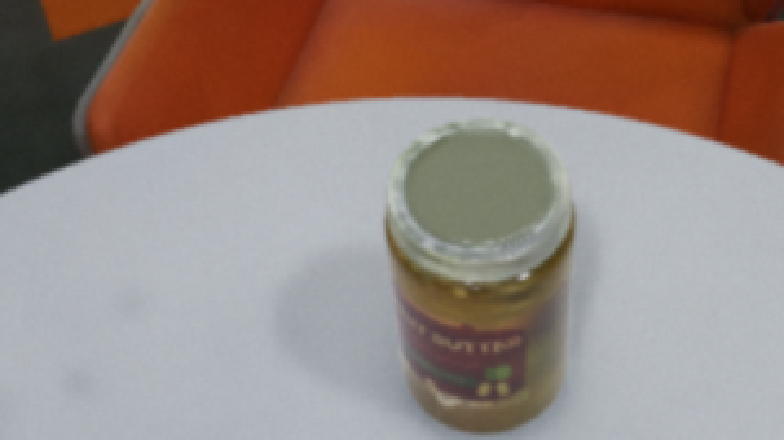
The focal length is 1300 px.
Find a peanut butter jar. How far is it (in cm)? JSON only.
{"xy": [518, 337], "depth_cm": 60.2}
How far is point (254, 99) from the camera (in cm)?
120.7
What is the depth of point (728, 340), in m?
0.702
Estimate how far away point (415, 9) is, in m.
1.303
